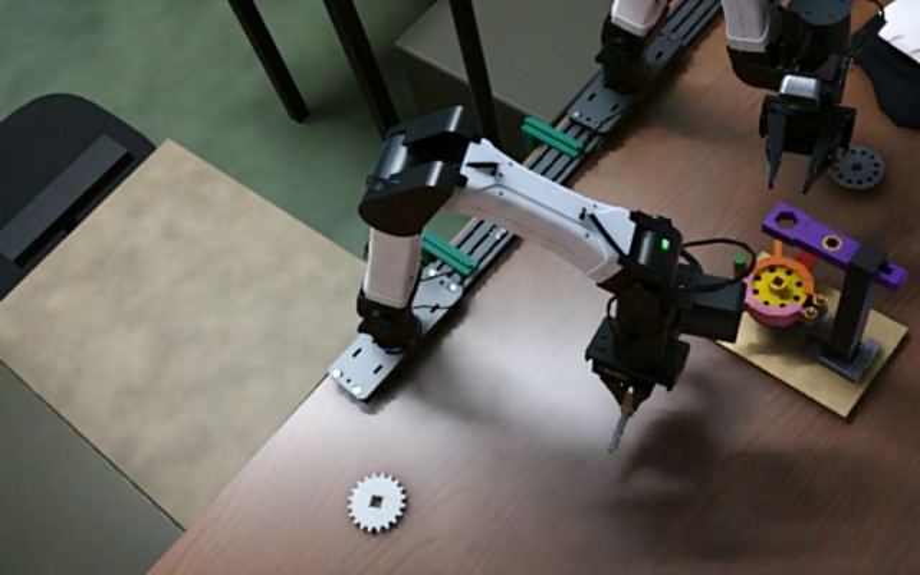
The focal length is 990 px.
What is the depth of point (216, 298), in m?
1.460
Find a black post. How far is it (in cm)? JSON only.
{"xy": [835, 352], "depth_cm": 115.3}
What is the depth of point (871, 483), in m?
1.103
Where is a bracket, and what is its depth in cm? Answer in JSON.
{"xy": [841, 249], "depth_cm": 101.2}
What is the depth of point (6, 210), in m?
1.955
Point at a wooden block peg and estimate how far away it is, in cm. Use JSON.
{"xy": [626, 414], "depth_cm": 114.7}
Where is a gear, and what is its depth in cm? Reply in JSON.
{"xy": [365, 503], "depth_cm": 120.3}
